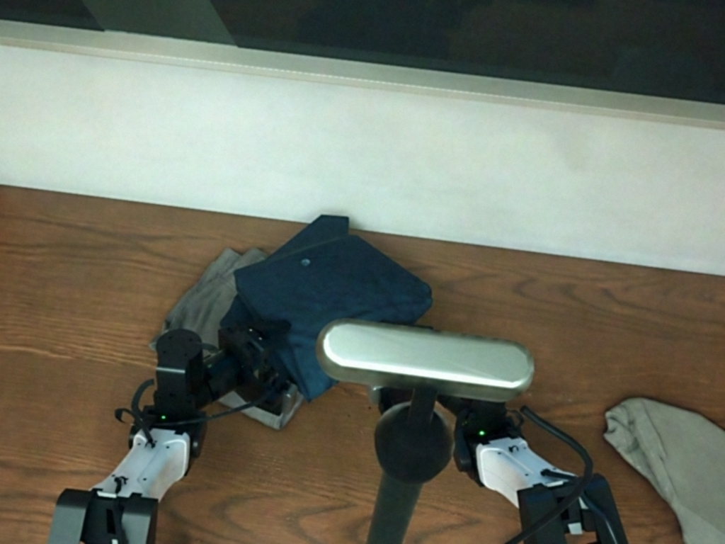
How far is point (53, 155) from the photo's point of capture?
1385mm

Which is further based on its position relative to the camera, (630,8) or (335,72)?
(335,72)

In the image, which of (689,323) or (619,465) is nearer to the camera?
(619,465)

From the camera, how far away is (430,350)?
0.292 m

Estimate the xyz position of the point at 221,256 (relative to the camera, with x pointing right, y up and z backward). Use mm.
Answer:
(-263, 29, -1389)

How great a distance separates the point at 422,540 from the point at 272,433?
292mm

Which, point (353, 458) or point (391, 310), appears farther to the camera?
point (353, 458)

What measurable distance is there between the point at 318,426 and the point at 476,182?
1.657ft

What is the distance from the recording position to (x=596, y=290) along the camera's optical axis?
1419 mm

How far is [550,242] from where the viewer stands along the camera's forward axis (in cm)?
143.3

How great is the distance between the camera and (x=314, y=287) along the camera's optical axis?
1128 millimetres

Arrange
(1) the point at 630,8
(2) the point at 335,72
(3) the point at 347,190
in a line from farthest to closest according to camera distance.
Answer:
(3) the point at 347,190 → (2) the point at 335,72 → (1) the point at 630,8

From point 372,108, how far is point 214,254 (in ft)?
1.419

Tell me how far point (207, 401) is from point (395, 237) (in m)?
0.596

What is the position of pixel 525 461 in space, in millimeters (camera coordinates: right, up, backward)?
(188, -218, -851)

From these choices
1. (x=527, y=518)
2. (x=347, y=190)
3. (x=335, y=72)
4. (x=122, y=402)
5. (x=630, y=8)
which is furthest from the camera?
(x=347, y=190)

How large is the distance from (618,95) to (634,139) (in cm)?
8.3

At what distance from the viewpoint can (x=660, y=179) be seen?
1.259m

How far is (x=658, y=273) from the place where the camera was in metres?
1.451

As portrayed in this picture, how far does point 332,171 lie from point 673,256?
677mm

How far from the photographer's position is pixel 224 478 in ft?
3.848

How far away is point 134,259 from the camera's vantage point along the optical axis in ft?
4.574

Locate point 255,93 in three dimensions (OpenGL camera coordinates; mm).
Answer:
(-174, 290, -1200)
